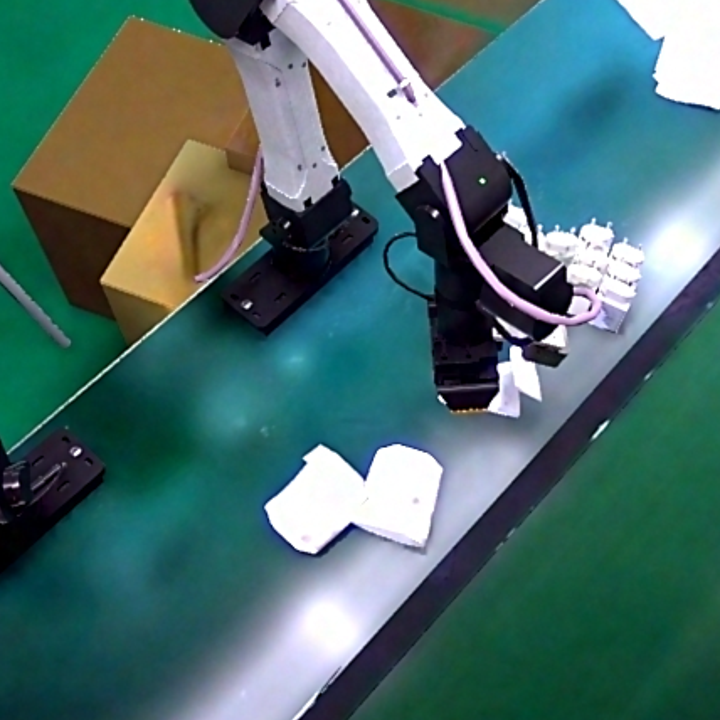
> What's the camera's distance to the point at (678,14)?
A: 20 inches
B: 53 inches
C: 12 inches
D: 32 inches
B
> What's the camera's distance to the white packet located at (303,524)?
A: 146 inches
B: 75 inches
C: 38 inches
D: 20 inches
C
> What's the camera's distance to the point at (468,140)?
A: 31 inches
B: 7 inches
C: 15 inches
D: 3 inches
A
